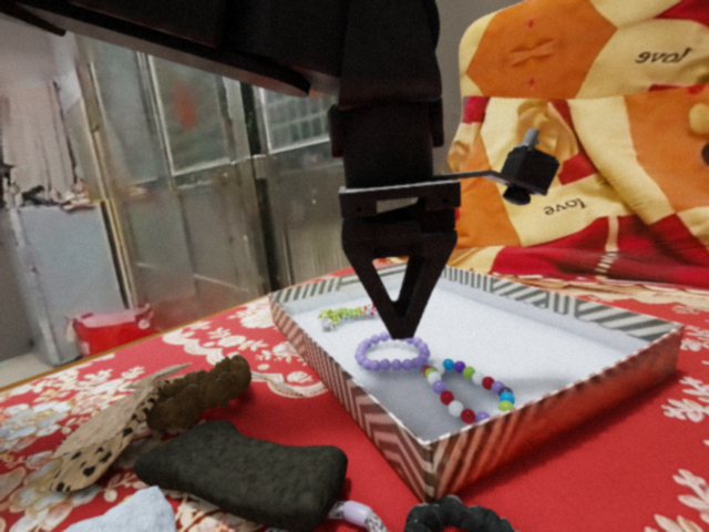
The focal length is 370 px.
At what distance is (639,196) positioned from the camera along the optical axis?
52.8 cm

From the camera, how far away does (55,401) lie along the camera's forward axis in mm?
338

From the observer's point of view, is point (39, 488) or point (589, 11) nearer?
point (39, 488)

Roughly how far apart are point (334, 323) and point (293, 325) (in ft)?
0.223

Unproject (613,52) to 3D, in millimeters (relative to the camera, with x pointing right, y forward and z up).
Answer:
(379, 547, 312)

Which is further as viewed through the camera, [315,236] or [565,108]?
[315,236]

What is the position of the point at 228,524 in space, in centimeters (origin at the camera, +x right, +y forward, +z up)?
(-6.5, 19.4, -13.4)

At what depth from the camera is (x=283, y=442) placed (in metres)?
0.252

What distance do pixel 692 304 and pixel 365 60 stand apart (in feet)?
1.458

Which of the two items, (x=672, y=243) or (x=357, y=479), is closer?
(x=357, y=479)

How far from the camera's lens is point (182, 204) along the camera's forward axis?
190.7cm

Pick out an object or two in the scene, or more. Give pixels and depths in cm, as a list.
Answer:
- spotted hair accessory [98,439]: 22.8 cm
- multicolour knobbly bracelet [331,324]: 42.7 cm
- dark elongated block [308,486]: 17.7 cm
- grey patterned hair tie [363,511]: 18.2 cm
- purple bead bracelet [424,354]: 33.0 cm
- multicolour round bead bracelet [435,377]: 26.9 cm

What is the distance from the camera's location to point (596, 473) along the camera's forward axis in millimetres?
201

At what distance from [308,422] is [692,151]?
0.637 m

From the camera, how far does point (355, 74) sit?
19.2 centimetres

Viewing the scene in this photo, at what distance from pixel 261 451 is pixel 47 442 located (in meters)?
0.191

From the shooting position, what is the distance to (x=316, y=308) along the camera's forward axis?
0.506m

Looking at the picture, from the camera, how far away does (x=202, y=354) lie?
0.408 m
